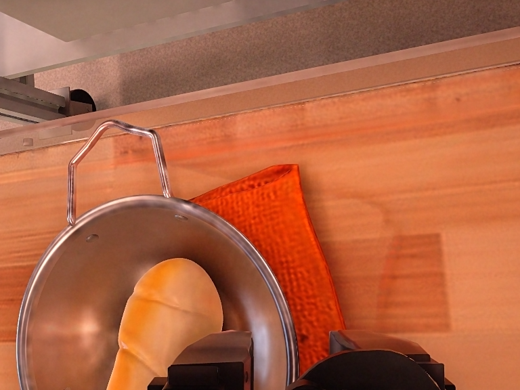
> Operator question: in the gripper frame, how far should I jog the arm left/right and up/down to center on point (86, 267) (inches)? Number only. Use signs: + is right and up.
[-2.7, +1.1]
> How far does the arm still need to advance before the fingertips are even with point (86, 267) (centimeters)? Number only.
3.2
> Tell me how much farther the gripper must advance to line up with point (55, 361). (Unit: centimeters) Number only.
3.2
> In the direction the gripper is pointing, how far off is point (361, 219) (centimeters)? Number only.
2.1
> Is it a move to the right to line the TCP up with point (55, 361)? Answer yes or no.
no
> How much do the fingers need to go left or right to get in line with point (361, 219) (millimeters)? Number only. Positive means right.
+24
